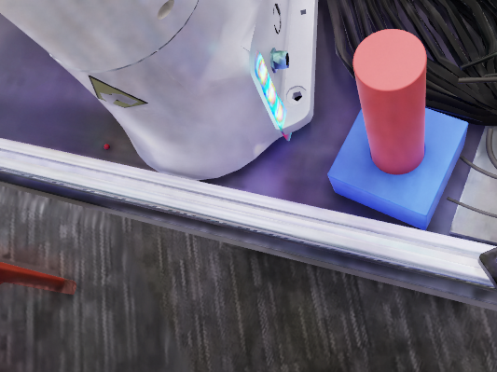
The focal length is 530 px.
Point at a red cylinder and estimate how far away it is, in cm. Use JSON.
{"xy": [399, 95], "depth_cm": 26.5}
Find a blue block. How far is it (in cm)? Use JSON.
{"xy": [413, 196], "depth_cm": 35.6}
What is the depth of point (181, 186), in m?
0.408
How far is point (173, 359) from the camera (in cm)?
128.4
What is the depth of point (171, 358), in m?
1.286
